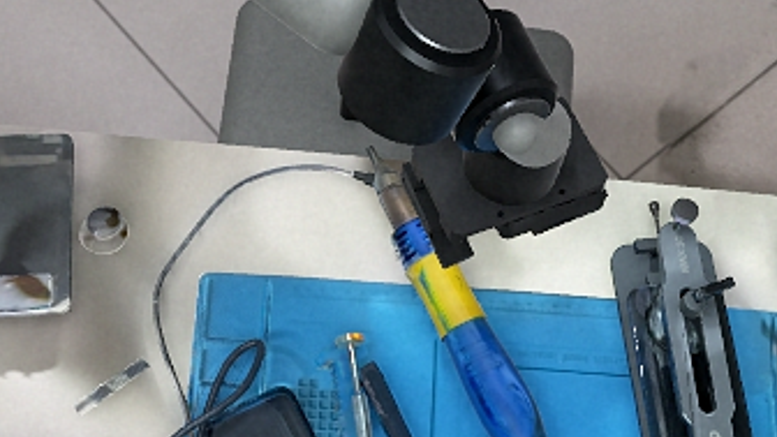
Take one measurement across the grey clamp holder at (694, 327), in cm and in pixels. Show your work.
Real size ≈ 6.9 cm
Opposite edges: (629, 366), (723, 349)
Apparent size = √((723 - 629)² + (366 - 349)²) = 96 px
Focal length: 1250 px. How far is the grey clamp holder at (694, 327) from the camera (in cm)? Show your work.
Depth = focal length × real size / apparent size = 1250 × 6.9 / 96 = 89.8 cm
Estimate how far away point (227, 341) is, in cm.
90.1
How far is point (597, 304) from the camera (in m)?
0.936
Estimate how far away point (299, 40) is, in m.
1.695
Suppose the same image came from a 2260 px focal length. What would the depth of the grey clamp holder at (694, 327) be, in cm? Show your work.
Depth = focal length × real size / apparent size = 2260 × 6.9 / 96 = 162.4 cm
